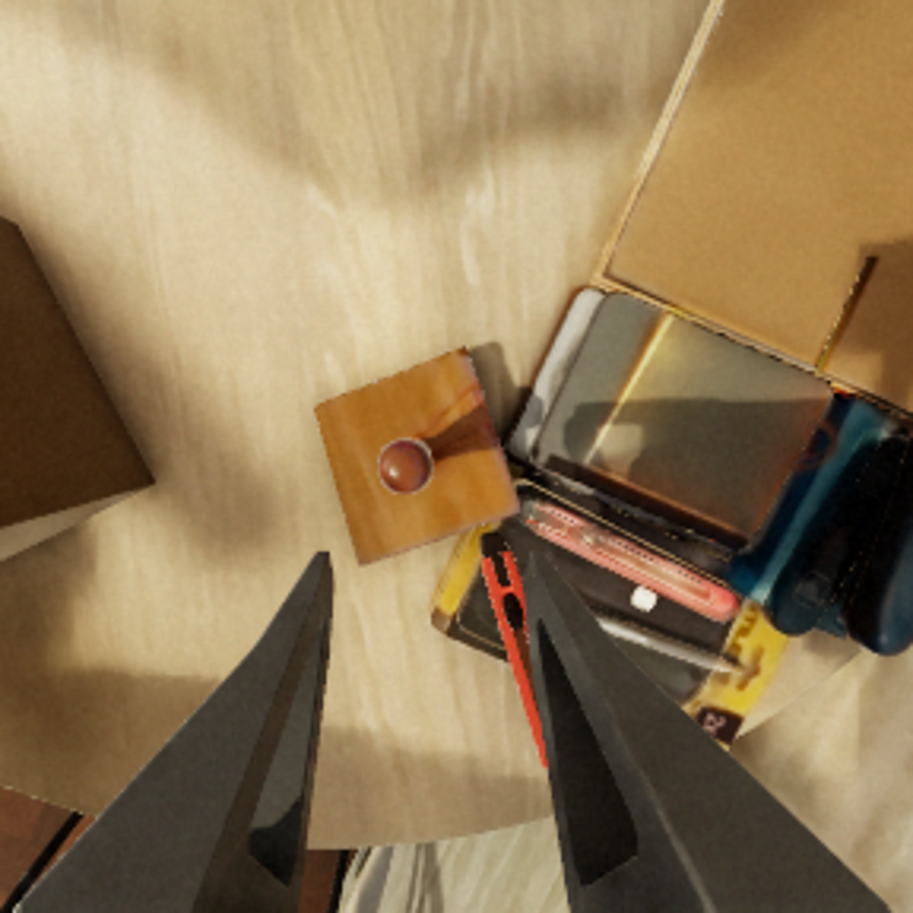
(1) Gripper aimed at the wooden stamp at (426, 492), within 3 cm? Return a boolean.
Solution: false
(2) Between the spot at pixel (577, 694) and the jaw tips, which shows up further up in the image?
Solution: the jaw tips
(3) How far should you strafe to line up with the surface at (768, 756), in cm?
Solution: right 23.2 cm
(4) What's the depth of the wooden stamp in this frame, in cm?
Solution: ~23.6 cm
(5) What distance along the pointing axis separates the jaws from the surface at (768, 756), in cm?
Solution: ~3.5 cm
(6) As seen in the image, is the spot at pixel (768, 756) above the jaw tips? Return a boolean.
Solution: false
